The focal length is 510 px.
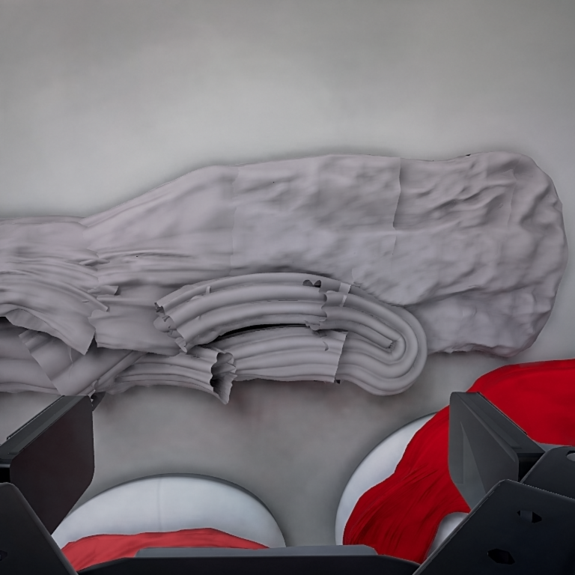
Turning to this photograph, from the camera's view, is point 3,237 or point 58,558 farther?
point 3,237

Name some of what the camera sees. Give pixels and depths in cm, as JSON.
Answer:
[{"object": "grey scarf", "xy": [284, 266], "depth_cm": 27.9}]

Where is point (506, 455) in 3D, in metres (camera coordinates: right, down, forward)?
(0.039, 0.030, 0.091)

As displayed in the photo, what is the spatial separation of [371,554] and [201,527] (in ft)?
0.878

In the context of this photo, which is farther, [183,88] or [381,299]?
[381,299]

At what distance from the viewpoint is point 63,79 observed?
0.243 meters

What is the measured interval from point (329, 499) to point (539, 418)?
0.482 feet

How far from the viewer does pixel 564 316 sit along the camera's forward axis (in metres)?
0.340

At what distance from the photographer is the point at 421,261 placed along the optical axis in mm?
294

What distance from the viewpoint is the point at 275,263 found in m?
0.276

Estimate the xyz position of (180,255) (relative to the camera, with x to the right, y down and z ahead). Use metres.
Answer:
(-0.055, -0.016, 0.260)

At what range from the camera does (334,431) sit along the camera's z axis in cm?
33.2

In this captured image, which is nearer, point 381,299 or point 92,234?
point 92,234

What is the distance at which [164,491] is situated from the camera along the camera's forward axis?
0.302 meters

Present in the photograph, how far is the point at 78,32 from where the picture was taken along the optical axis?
23.9 cm

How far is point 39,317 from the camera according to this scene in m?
0.240

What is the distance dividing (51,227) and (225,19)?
0.132m

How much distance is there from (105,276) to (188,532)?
15.0cm
